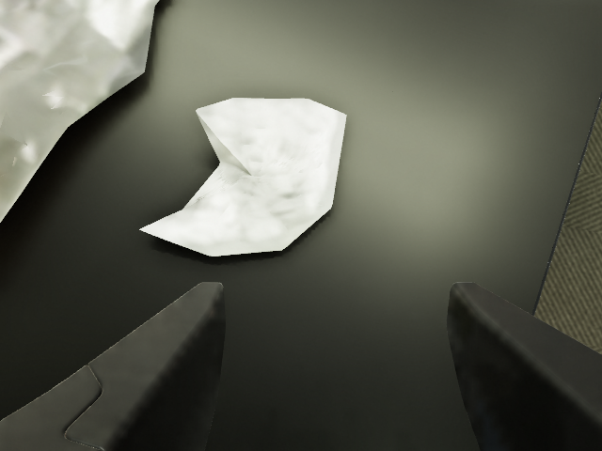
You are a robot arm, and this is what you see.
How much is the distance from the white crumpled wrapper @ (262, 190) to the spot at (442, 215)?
74 mm.
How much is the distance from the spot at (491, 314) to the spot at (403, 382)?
142 mm.
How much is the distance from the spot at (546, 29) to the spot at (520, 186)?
72 mm.
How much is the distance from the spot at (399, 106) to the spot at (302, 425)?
136 mm.
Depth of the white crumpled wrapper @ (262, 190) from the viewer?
229 mm.
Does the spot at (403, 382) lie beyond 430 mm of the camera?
No.
